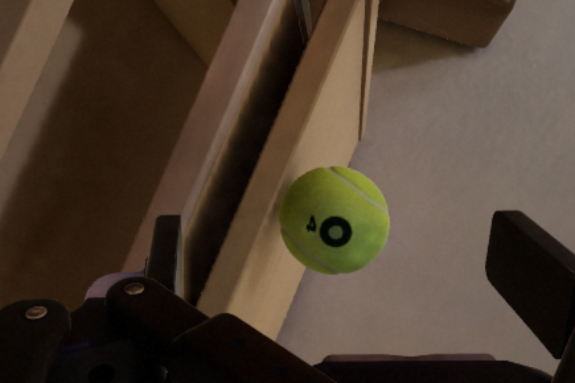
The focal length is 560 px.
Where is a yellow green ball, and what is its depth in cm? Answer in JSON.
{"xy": [348, 218], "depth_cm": 31.2}
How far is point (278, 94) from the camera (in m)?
0.44
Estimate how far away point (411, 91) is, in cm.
86.1
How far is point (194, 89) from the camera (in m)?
0.65
